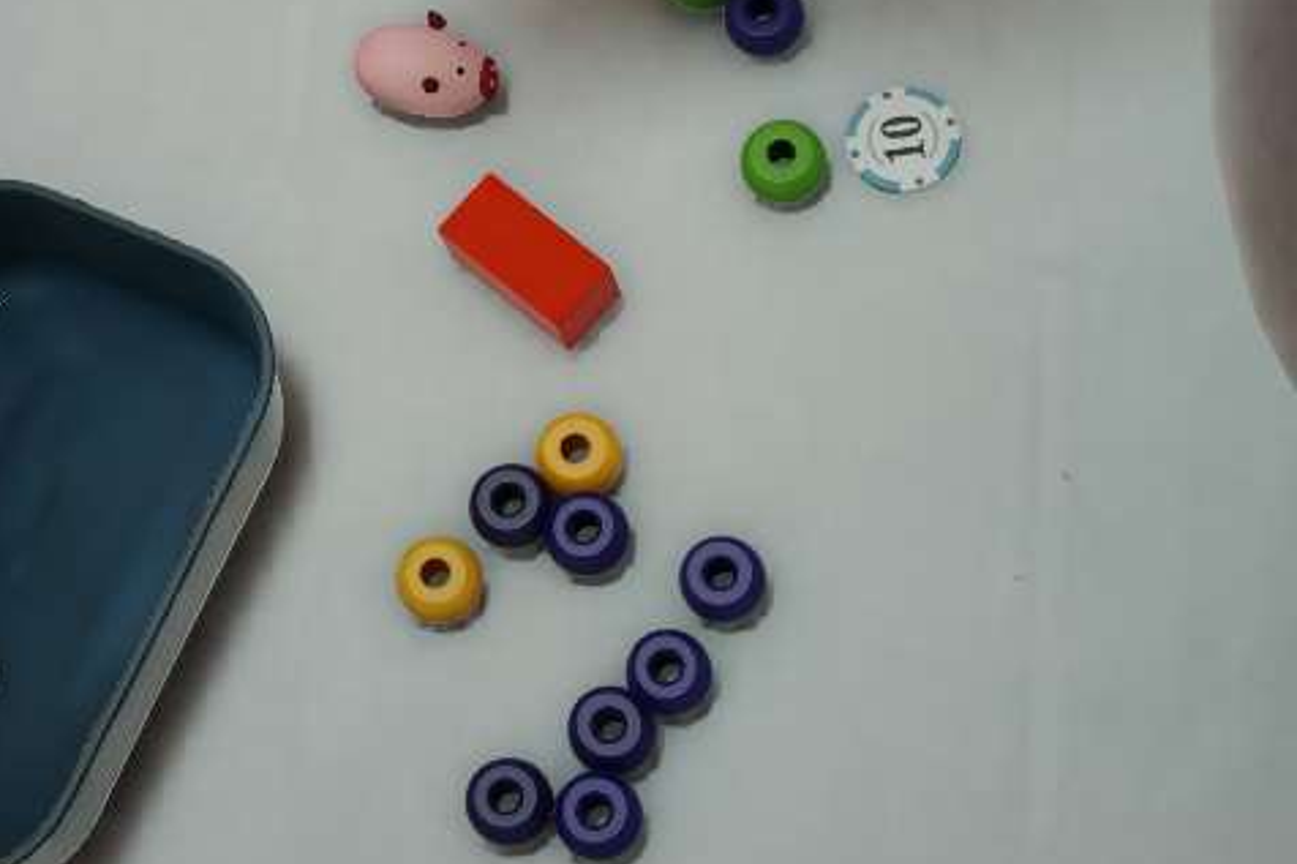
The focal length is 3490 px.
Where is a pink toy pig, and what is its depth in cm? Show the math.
Location: (382, 66)
Edges: (375, 30), (470, 110)
Size in the image = sqrt((470 - 375)**2 + (110 - 30)**2) = 124 px
Real size ~ 4.7 cm
Distance = focal length * real size / size in the image = 3490 * 4.7 / 124 = 132.3 cm
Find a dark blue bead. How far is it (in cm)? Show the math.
Location: (630, 827)
Edges: (553, 816), (642, 816)
Size in the image = 642 - 553 = 89 px
Real size ~ 3.0 cm
Distance = focal length * real size / size in the image = 3490 * 3.0 / 89 = 117.6 cm
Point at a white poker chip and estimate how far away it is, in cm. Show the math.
Location: (916, 156)
Edges: (844, 140), (961, 140)
Size in the image = 961 - 844 = 117 px
Real size ~ 4.2 cm
Distance = focal length * real size / size in the image = 3490 * 4.2 / 117 = 125.3 cm
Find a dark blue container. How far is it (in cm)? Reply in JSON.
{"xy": [17, 391], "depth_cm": 131.4}
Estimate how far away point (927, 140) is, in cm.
126.7
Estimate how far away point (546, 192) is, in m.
1.298
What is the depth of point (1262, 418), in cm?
120.4
